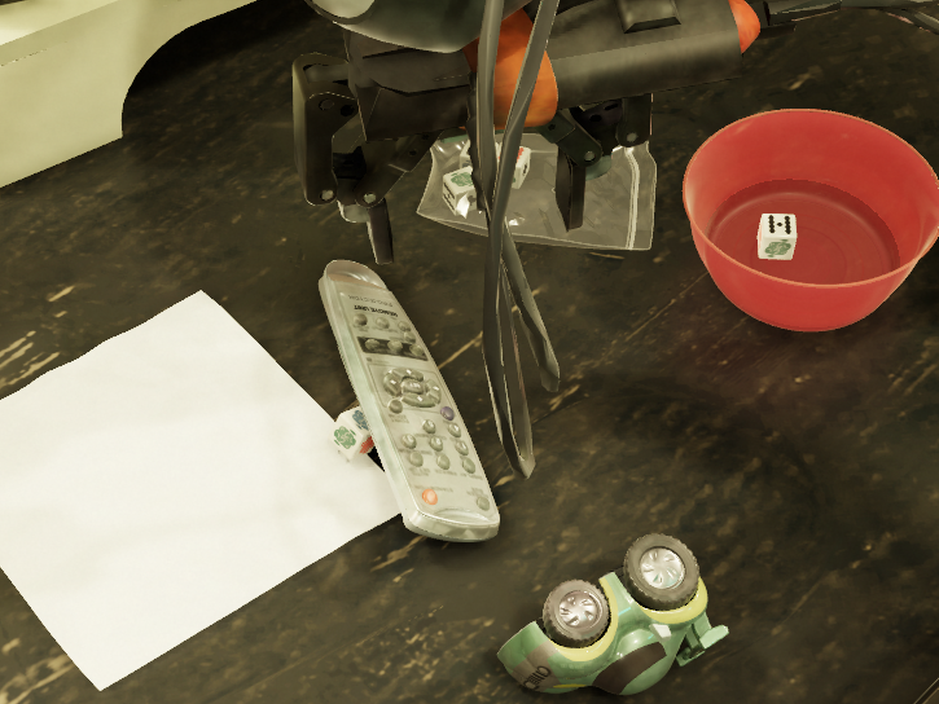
Depth comparison of the toy car at (623, 630) and the red bowl at (828, 161): the farther is the red bowl.
Judging from the image, the toy car at (623, 630) is about eight centimetres long.
In camera coordinates, the silver remote at (430, 434) has a depth of eighty-nine centimetres.
The real-world width of the white paper at (156, 511) is close to sixteen centimetres.
